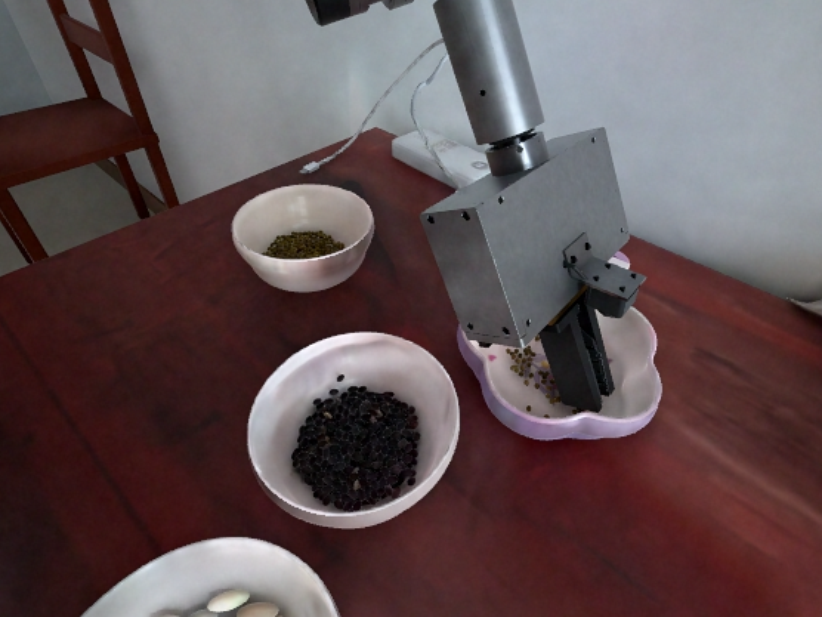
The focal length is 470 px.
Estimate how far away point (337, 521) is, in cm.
22.8
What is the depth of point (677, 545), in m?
0.278
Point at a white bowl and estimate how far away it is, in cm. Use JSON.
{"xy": [291, 449], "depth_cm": 29.5}
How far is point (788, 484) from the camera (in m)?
0.311
